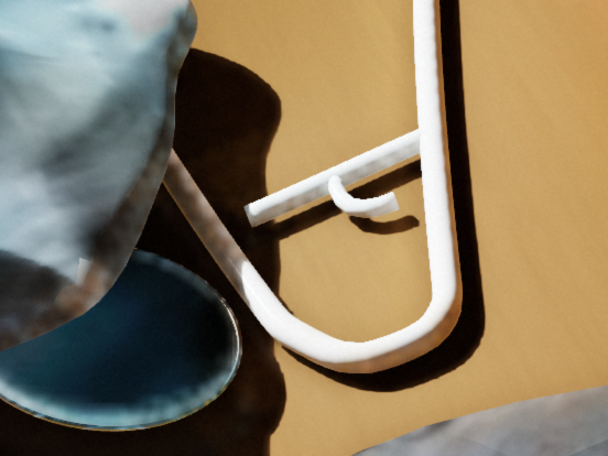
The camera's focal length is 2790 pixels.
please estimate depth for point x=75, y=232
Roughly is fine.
About 57 cm from the camera.
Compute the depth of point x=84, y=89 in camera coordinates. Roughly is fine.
It's roughly 61 cm from the lens.
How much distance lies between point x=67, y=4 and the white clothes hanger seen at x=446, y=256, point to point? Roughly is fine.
They're about 11 cm apart.
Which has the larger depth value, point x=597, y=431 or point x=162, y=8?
Point x=162, y=8.
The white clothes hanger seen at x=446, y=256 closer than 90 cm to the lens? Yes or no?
yes
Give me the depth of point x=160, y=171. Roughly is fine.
That's 61 cm.
